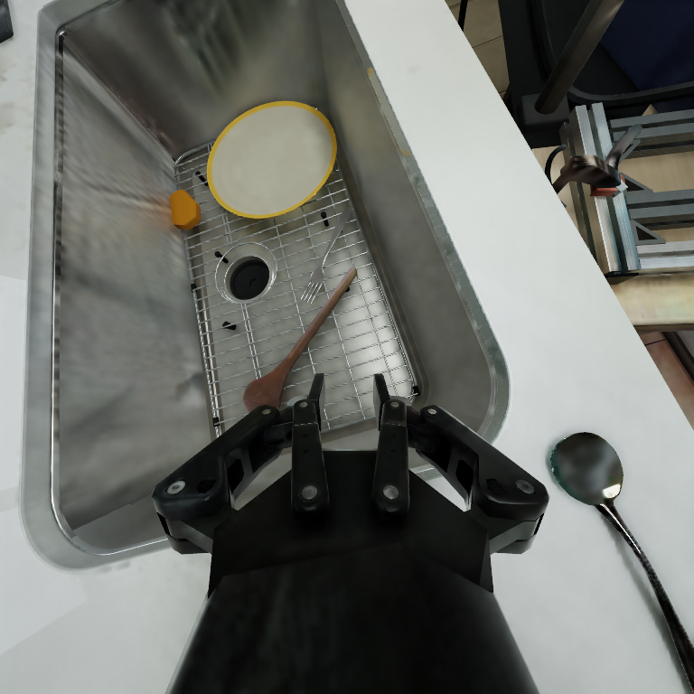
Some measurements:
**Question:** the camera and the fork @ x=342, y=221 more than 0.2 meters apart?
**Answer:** yes

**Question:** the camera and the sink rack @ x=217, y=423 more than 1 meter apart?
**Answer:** no

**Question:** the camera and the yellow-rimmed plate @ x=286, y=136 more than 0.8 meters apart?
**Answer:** no

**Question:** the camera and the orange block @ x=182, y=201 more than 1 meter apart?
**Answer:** no

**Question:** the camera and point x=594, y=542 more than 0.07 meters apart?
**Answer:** yes

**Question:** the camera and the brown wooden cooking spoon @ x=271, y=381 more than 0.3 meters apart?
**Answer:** yes

